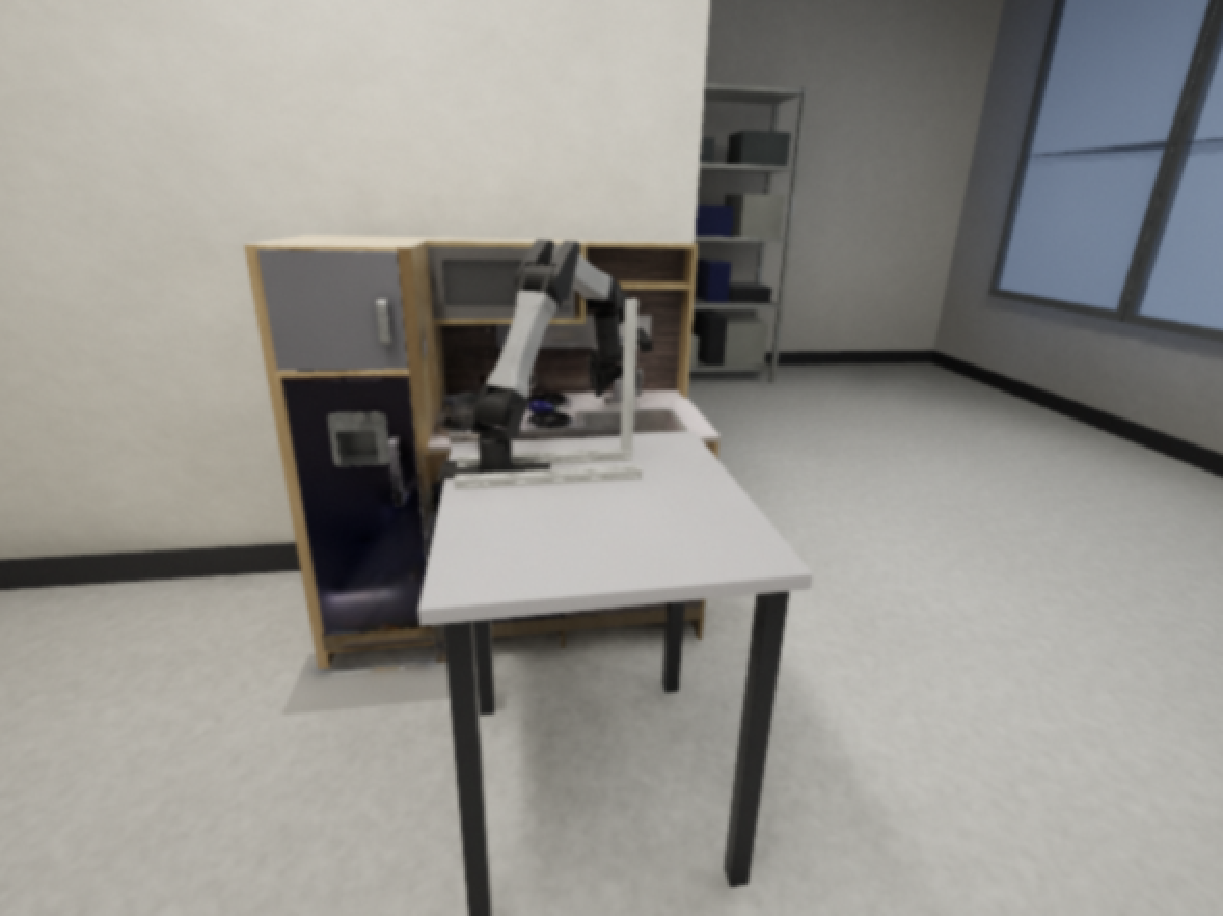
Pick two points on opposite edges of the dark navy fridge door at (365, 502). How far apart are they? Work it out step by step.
Real size ≈ 25.6 cm
Edges: (303, 508), (421, 497)
Size in pixels = sqrt((421 - 303)^2 + (508 - 497)^2) = 119 px
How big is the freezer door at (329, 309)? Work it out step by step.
Real size ≈ 25.8 cm
Edges: (268, 310), (402, 308)
Size in pixels = sqrt((402 - 268)^2 + (310 - 308)^2) = 134 px
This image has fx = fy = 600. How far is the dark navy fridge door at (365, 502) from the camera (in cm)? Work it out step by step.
Depth = focal length * real size / size in pixels = 600 * 25.6 / 119 = 129.1 cm
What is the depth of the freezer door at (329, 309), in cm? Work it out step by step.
Depth = focal length * real size / size in pixels = 600 * 25.8 / 134 = 115.5 cm
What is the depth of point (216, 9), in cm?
141.0
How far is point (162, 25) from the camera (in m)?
1.405
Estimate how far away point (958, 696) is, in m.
1.483
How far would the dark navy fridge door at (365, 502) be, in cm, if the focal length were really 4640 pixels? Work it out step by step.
Depth = focal length * real size / size in pixels = 4640 * 25.6 / 119 = 998.2 cm
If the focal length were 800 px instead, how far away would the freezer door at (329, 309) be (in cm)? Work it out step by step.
Depth = focal length * real size / size in pixels = 800 * 25.8 / 134 = 154.0 cm
